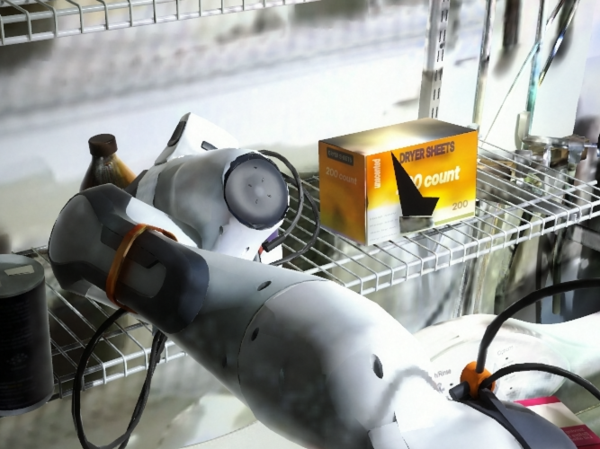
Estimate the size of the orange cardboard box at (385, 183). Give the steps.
Physical size: about 21.4 cm
Endpoints: (319, 198), (476, 164)
Size in the image = sqrt((476 - 319)^2 + (198 - 164)^2) = 161 px
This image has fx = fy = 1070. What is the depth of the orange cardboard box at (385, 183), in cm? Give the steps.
Depth = focal length * physical size / size in the image = 1070 * 21.4 / 161 = 142.2 cm
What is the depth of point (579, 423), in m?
1.349
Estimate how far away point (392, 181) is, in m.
1.358
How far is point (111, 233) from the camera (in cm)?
85.3
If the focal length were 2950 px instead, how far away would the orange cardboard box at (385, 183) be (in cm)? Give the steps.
Depth = focal length * physical size / size in the image = 2950 * 21.4 / 161 = 392.1 cm
